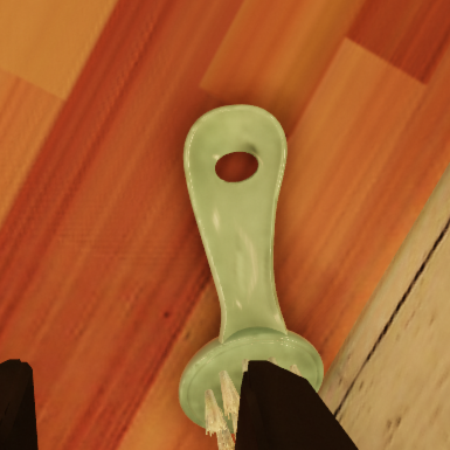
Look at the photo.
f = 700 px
- left or right from the jaws to the brush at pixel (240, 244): right
- L/R offset from the gripper to the spot at pixel (264, 60) (metres): right 0.03
- forward gap from the fingertips along the gripper's pointing direction to the brush (metres): 0.07
- the spot at pixel (264, 60) offset above or below gripper aim (wrist camera) (metres): up 0.05
- remaining end effector advance to the spot at pixel (264, 60) (metres): 0.08
